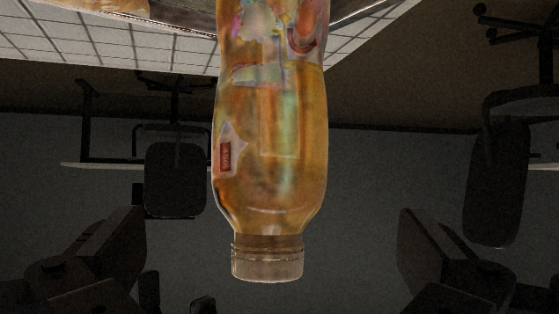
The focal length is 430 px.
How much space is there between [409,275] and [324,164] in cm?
10.1

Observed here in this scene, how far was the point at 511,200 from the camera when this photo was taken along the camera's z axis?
1.770 meters

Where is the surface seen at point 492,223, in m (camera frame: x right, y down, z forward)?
(0.925, 0.291, 1.885)

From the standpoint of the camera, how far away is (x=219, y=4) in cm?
23.2

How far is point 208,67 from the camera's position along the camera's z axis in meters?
0.496

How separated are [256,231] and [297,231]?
23 mm

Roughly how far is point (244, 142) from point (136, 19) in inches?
6.10

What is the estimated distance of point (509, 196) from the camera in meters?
1.793

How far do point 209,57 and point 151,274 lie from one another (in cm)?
23.0

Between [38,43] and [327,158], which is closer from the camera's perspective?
[327,158]

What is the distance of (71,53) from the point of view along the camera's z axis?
1.485ft

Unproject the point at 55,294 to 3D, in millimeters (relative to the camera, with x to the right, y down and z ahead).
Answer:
(-46, 28, 89)

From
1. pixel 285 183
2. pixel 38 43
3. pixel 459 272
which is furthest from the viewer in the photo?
pixel 38 43

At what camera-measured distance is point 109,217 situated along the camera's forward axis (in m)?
0.130

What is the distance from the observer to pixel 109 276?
0.114 metres

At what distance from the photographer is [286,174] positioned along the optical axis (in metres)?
0.211

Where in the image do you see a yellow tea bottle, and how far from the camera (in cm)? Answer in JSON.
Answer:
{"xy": [277, 56], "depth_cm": 21.7}

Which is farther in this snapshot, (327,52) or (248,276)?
(327,52)
